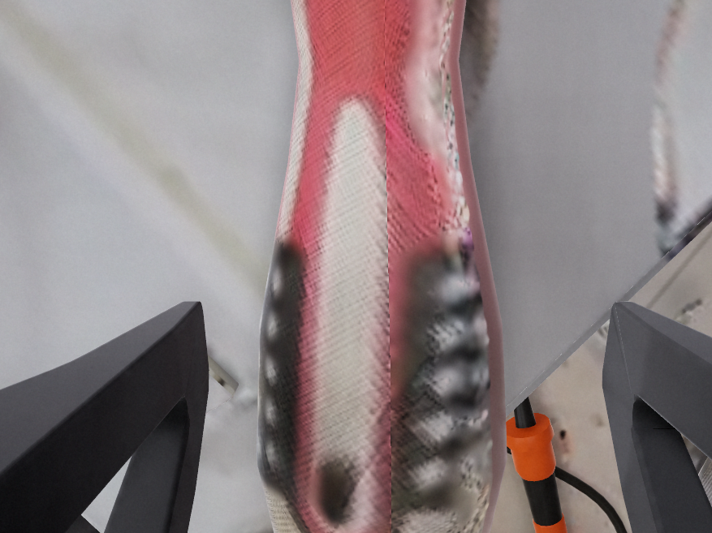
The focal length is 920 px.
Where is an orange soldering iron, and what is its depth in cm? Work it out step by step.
Location: (526, 456)
Edge pixels: (515, 468), (556, 463)
Span in the image = sqrt((556 - 515)**2 + (468 - 463)**2) = 41 px
Real span ~ 2.7 cm
Distance = focal length * real span / span in the image = 920 * 2.7 / 41 = 60.6 cm
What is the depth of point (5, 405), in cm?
8.0
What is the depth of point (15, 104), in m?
0.160
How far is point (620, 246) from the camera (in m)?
0.161
